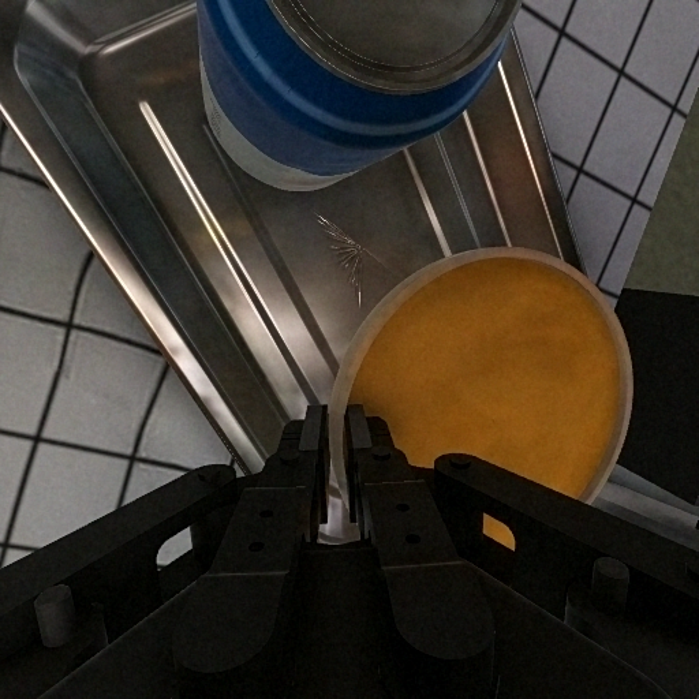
Quick one: depth of pixel [228, 545]? Roughly is fine.
7 centimeters
Can you estimate how far pixel [322, 339] is from pixel [276, 350]? Roughly is fine.
2 centimeters
I need to know: is pixel [412, 112] nearer the camera than pixel [276, 350] is?
Yes
is pixel [428, 296] behind pixel [322, 339] depth-wise
No
Taking depth into account, what's the distance between pixel [428, 296] and pixel [412, 112]? Roughly is fine.
6 centimeters
